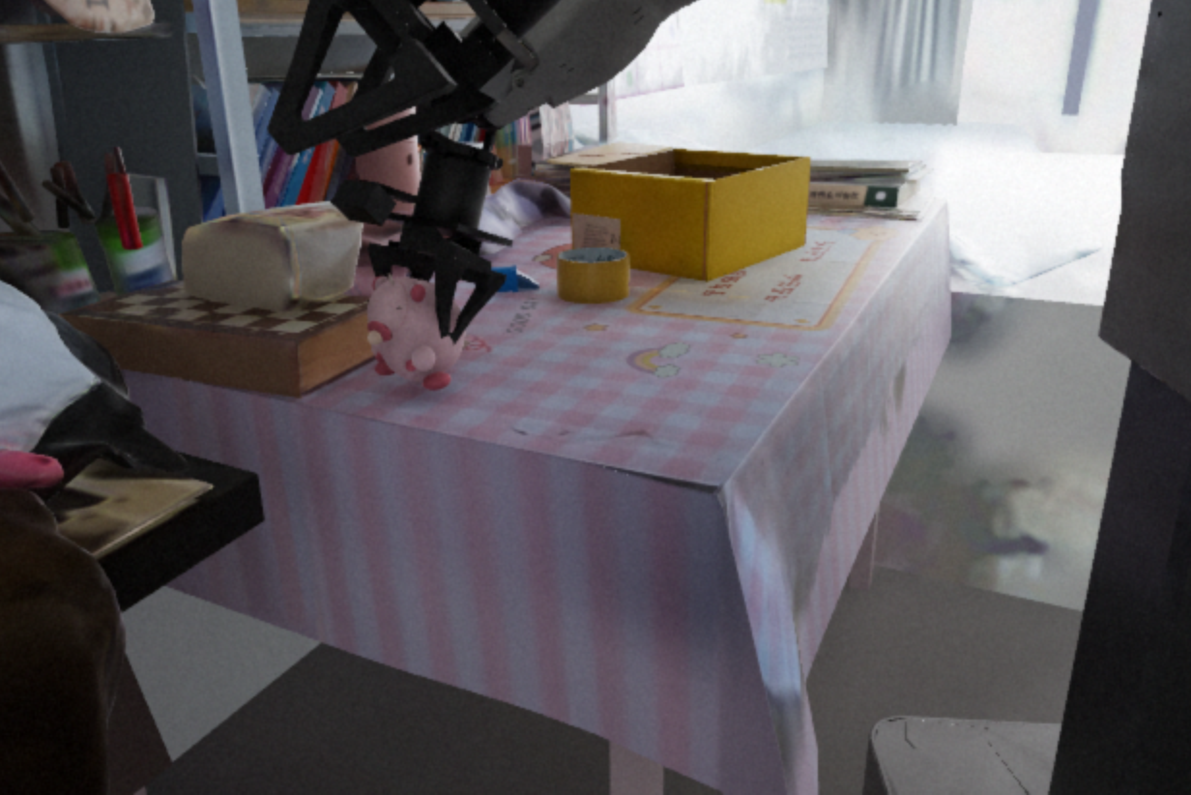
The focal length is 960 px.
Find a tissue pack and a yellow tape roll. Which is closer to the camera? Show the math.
Tissue pack: at (300, 240), depth ≈ 86.6 cm
Yellow tape roll: at (580, 267), depth ≈ 105.0 cm
Compare the depths: 86.6 < 105.0
Answer: tissue pack
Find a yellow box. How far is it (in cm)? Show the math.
Position in the image: (768, 198)
Opposite edges: (570, 207), (805, 221)
Apparent size = sqrt((805 - 570)^2 + (221 - 207)^2) = 235 px
Real size ≈ 31.6 cm
Distance from the camera = focal length * real size / apparent size = 960 * 31.6 / 235 = 129.1 cm
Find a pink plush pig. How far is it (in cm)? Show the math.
Position in the image: (405, 312)
Opposite edges: (404, 378), (428, 282)
Apparent size = sqrt((428 - 404)^2 + (378 - 282)^2) = 99 px
Real size ≈ 8.3 cm
Distance from the camera = focal length * real size / apparent size = 960 * 8.3 / 99 = 80.5 cm
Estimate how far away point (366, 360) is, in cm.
89.1
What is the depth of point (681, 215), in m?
1.136
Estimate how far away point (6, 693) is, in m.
0.469
